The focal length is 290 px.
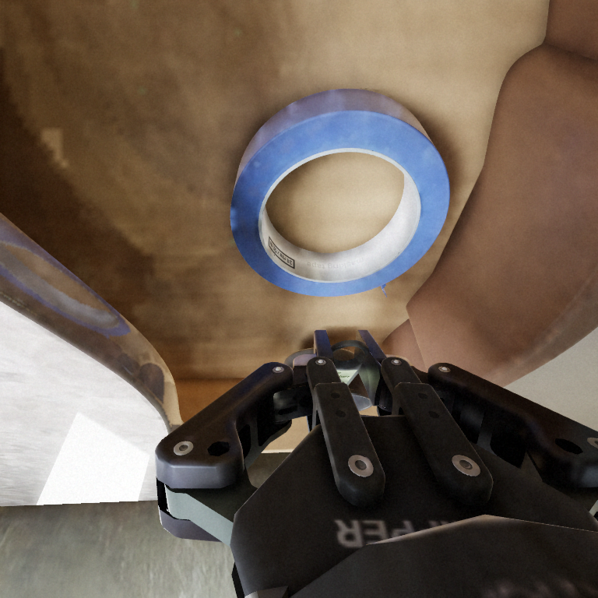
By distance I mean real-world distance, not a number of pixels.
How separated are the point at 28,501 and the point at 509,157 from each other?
18.52 inches

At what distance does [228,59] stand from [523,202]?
137 millimetres

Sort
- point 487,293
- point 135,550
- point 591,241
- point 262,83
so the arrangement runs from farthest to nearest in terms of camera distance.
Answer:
point 135,550 → point 487,293 → point 262,83 → point 591,241

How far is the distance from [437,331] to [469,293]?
0.04 meters

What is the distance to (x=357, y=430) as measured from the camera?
3.19 inches

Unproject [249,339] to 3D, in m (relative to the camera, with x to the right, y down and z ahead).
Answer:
(-0.046, 0.038, 0.274)

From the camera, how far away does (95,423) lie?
0.13 metres

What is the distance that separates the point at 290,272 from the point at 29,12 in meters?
0.14

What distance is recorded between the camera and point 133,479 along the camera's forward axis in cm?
22.3

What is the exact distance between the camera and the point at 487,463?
8.0 centimetres

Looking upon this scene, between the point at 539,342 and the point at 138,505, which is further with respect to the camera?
the point at 138,505

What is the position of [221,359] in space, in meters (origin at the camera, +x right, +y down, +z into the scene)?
(-0.079, 0.062, 0.300)

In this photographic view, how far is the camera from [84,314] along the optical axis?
0.08 meters

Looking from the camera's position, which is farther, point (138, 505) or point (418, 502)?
point (138, 505)

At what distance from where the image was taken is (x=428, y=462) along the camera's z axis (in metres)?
0.08

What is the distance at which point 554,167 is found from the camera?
0.11 meters

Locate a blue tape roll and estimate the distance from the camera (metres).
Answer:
(307,269), 0.181 metres

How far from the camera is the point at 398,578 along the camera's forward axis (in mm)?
35
